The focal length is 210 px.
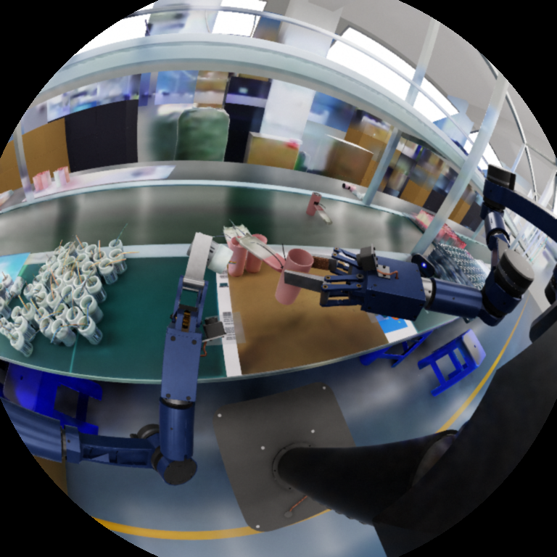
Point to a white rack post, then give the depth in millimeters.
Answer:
(434, 225), 680 millimeters

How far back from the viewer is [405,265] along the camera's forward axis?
0.27 metres

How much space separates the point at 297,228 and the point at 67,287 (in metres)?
0.71

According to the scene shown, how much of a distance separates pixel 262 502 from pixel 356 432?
2.485 ft

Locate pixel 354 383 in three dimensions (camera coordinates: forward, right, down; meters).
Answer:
(1.166, 0.487, 0.673)

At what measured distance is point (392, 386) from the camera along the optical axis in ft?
3.89

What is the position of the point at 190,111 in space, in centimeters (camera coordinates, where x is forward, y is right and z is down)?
(120.5, -71.5, -135.6)

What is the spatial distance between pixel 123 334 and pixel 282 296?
0.31 meters

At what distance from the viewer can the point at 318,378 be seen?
3.773 ft

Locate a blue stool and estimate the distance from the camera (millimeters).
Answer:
(476, 356), 927 millimeters

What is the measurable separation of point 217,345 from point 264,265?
9.65 inches

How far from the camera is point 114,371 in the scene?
0.26m

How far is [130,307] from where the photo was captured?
0.36 metres

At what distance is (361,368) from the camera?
1250mm

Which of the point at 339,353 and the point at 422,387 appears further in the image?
the point at 422,387

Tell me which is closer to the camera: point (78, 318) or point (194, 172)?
point (78, 318)

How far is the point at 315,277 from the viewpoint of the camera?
273mm

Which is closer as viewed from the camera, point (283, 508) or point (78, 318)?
point (78, 318)

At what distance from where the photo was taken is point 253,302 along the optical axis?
446mm
